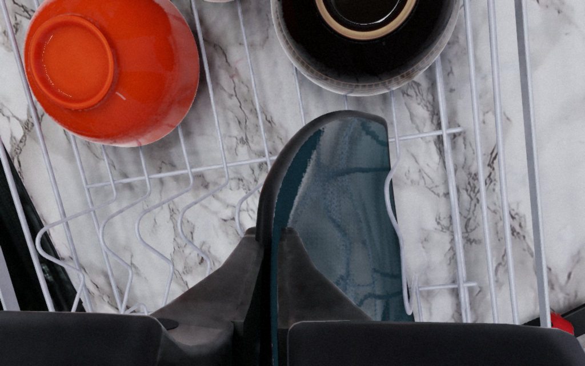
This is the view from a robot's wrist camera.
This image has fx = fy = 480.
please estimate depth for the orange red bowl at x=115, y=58 Approx. 267 mm
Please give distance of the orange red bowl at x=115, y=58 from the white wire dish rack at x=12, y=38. Approx. 93 mm
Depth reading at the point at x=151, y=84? Approx. 283 mm
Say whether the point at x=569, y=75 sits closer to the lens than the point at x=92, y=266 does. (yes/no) Yes
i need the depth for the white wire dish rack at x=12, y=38 Approx. 307 mm
